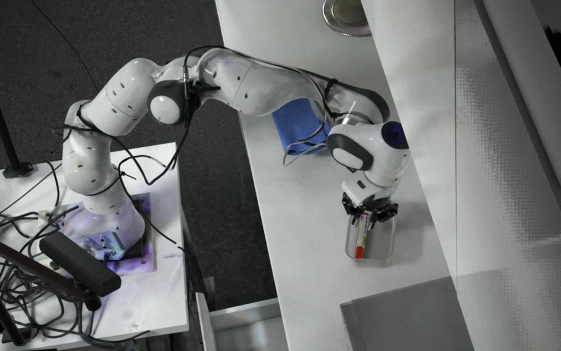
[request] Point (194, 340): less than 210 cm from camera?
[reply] no
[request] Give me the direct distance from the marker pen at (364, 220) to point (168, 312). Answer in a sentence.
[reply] It comes to 54 cm.
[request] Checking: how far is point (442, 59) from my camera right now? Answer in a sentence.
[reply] It's 157 cm away.
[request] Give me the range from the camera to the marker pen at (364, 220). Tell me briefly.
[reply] Somewhere near 279 cm.
